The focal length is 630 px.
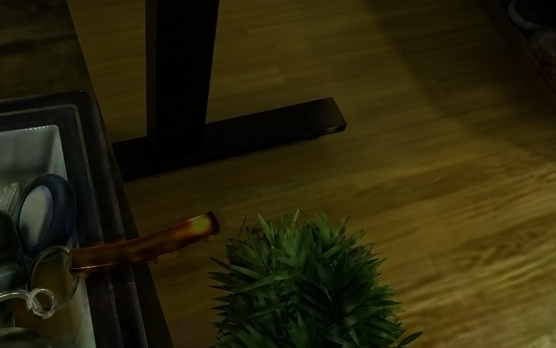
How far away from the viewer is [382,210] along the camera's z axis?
1221 millimetres

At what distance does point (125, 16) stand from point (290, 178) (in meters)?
0.528

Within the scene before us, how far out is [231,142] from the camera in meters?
1.161

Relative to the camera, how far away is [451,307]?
1134 millimetres

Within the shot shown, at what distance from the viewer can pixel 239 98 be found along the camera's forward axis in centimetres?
131.0

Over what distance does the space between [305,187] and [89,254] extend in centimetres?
98.8

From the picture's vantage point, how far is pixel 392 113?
1.358m

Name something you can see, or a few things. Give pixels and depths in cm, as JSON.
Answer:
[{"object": "small palm", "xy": [275, 309], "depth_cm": 65.7}]

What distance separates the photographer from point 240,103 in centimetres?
130.5

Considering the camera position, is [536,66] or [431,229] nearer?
[431,229]

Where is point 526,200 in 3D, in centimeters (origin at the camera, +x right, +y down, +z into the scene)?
(50.2, 5.3, 129.2)

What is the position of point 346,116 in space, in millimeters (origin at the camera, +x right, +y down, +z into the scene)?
(144, -121, 1333)

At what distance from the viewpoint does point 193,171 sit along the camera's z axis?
1197 mm

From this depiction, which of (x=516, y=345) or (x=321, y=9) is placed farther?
(x=321, y=9)

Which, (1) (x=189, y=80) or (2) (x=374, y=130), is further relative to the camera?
(2) (x=374, y=130)

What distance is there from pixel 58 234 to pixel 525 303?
1.082 m

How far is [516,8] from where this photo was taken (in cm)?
146.5

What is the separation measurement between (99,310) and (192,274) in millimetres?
860
